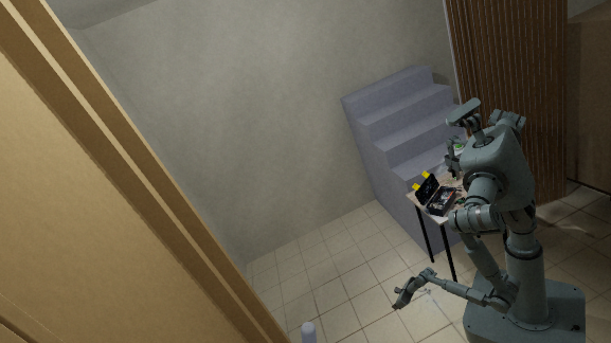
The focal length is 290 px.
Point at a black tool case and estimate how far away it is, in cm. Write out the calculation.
Location: (426, 194)
Endpoints: (415, 183), (449, 206)
Size in pixels = √((449 − 415)² + (206 − 183)²) = 41 px
Actual size ≈ 27.3 cm
Depth = focal length × actual size ÷ size in pixels = 290 × 27.3 ÷ 41 = 193.1 cm
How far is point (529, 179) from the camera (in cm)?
124.4
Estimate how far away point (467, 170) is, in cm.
118.1
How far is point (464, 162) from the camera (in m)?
1.203
